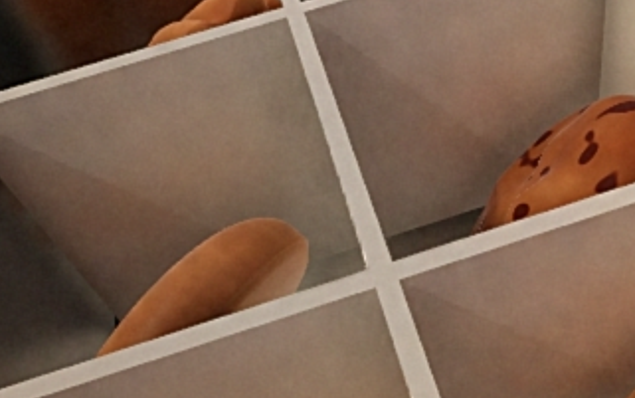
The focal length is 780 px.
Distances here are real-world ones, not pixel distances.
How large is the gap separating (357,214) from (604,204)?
0.024m

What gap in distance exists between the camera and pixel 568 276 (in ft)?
0.255

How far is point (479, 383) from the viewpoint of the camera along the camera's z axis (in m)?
0.090

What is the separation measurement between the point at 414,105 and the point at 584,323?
4.5 centimetres

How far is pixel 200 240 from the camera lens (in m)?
0.129

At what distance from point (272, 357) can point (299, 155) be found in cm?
4.9

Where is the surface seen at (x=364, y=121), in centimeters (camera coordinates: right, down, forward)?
(0.7, -1.2, 11.7)

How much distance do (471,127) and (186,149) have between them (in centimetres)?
4.4

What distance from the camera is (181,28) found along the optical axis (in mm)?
116

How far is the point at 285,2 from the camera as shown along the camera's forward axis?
0.104 metres

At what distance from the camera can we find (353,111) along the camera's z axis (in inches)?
4.55

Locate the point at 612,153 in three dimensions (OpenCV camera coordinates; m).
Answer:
(0.036, -0.006, 0.091)

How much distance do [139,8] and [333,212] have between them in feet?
0.180

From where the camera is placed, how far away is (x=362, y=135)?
0.392 ft

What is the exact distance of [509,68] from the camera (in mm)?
115

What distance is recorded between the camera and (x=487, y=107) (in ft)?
0.395

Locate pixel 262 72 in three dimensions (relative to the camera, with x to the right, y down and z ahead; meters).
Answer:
(-0.007, -0.017, 0.107)

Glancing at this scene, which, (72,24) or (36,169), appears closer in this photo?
(36,169)

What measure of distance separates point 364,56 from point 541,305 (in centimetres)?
4.5
